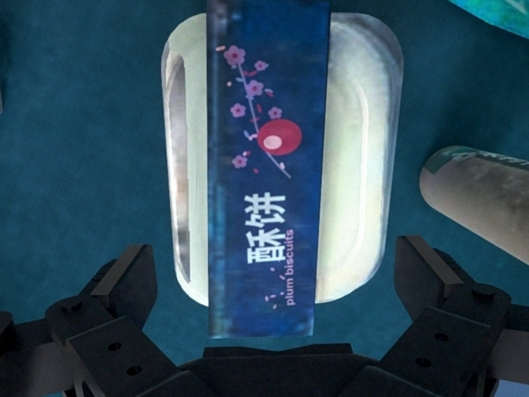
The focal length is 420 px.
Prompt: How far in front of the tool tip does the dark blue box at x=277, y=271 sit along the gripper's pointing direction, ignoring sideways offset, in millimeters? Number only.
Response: 62

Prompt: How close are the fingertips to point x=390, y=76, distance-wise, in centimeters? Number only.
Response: 13.9

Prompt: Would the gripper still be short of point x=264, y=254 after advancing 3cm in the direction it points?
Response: Yes.

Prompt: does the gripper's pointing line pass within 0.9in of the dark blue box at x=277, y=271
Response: No.

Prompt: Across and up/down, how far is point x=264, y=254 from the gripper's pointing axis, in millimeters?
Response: 4 to the left, 28 down

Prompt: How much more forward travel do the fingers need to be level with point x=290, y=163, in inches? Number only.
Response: 2.6

